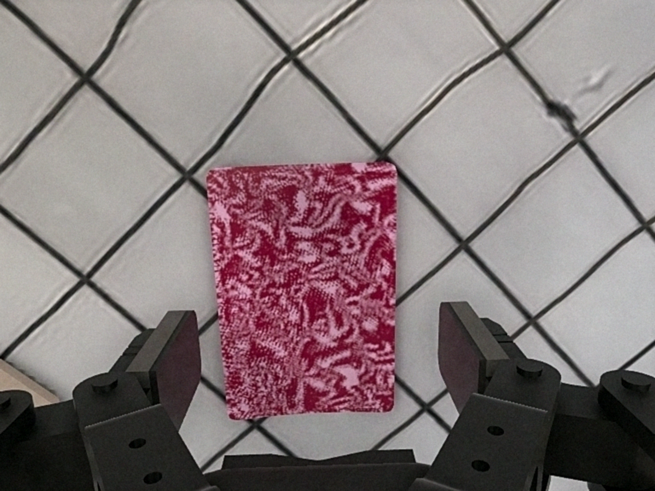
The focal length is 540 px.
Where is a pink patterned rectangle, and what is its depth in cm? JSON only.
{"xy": [329, 314], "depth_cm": 17.9}
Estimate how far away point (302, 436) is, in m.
0.194
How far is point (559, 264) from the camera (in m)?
0.179
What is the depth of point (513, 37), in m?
0.158
